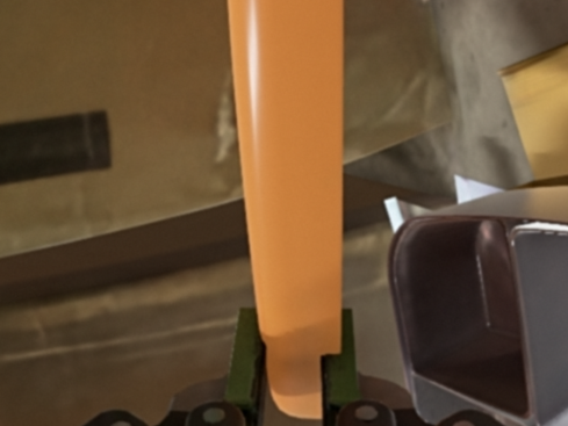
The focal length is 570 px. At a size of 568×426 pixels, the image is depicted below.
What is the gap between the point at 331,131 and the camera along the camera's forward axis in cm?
9.9

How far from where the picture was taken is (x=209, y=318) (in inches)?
15.83

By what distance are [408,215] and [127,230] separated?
265mm

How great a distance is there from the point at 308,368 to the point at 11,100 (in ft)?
0.858

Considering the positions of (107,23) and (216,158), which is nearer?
(107,23)

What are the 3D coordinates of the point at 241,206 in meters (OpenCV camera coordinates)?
(-0.042, -0.007, 0.560)

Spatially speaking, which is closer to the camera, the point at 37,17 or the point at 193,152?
the point at 37,17

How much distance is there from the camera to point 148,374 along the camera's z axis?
1.278 feet

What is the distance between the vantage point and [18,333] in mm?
351

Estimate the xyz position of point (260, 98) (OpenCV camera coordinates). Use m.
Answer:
(-0.004, -0.020, 0.097)

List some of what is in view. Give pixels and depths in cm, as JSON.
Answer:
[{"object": "orange slab", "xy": [282, 130], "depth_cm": 9.9}, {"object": "brown insert", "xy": [454, 325], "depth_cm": 33.2}]

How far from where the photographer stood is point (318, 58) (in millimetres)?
91

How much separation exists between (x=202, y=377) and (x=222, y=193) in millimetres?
138

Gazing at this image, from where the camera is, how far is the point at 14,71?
0.308m

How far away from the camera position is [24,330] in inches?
13.88

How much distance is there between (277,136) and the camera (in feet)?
0.329

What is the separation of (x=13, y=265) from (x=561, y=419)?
0.404 metres

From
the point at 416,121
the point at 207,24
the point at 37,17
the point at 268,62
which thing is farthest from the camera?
the point at 416,121
